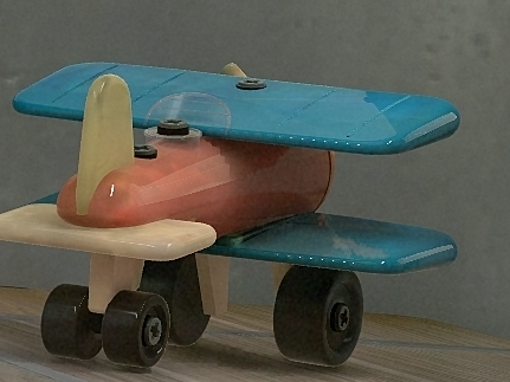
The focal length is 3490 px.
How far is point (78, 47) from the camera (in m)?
2.324
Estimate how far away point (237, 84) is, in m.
1.952
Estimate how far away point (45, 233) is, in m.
1.809
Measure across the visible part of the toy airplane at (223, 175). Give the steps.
Real size ≈ 14.2 cm
Edge pixels: (223, 68), (223, 313)
Apparent size = 313 - 68 = 245 px
